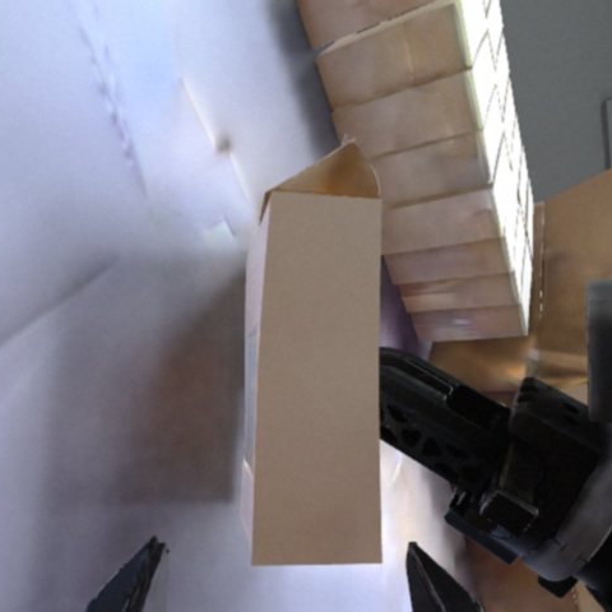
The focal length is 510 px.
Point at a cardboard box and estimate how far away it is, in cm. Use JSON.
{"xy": [286, 509], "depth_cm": 13.3}
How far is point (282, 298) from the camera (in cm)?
14.4
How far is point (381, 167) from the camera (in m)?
0.342
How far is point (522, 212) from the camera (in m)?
0.454
